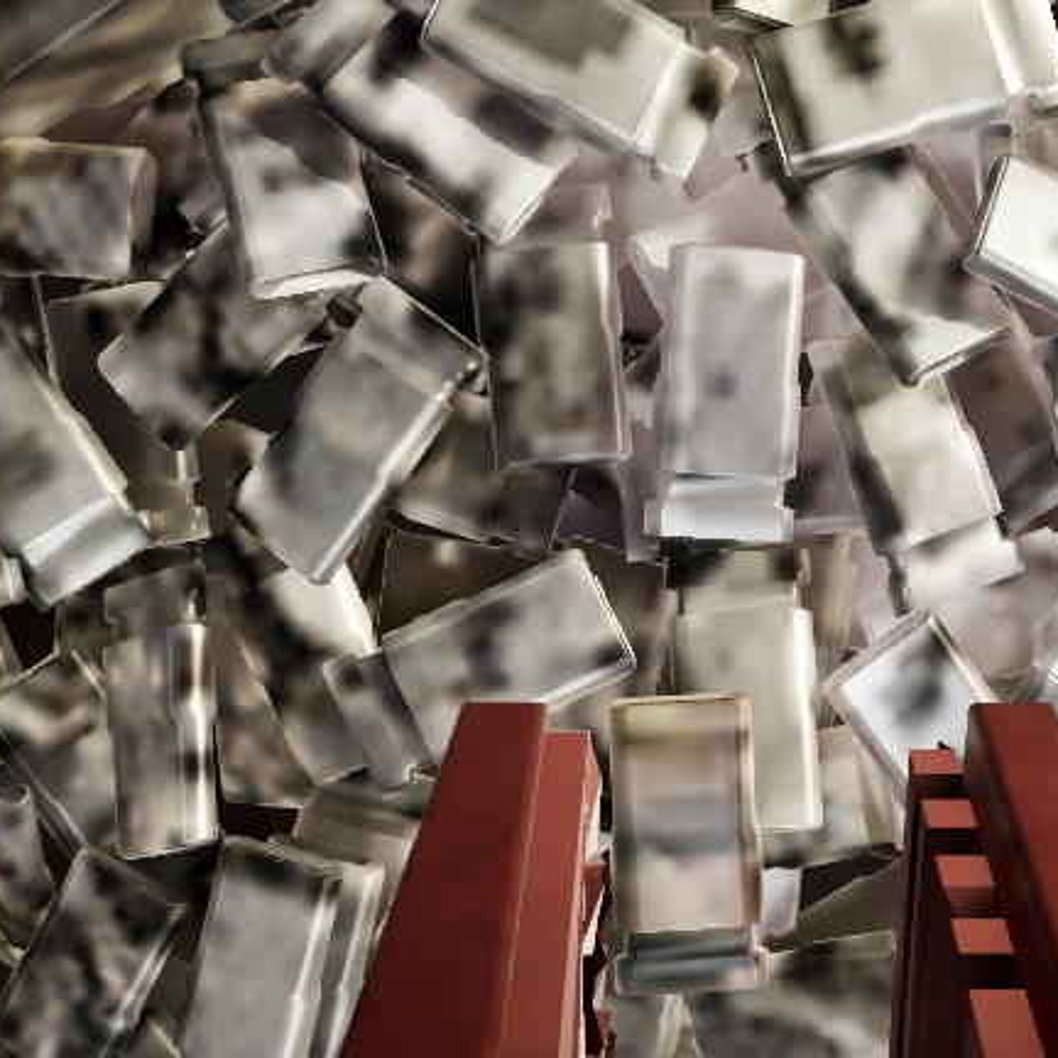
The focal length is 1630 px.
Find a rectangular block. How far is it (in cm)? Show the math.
Pixel: (890, 45)
Edges: (764, 110), (1055, 27)
Apparent size = √((1055 - 764)² + (110 - 27)²) = 303 px
Physical size ≈ 1.7 cm
Depth = focal length × physical size / apparent size = 1630 × 1.7 / 303 = 9.1 cm
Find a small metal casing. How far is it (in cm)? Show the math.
Pixel: (662, 870)
Edges: (676, 696), (692, 991)
Apparent size = √((692 - 676)² + (991 - 696)²) = 295 px
Physical size ≈ 1.7 cm
Depth = focal length × physical size / apparent size = 1630 × 1.7 / 295 = 9.4 cm
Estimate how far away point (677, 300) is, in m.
0.09
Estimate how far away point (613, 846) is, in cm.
9.3
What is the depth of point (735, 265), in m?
0.09
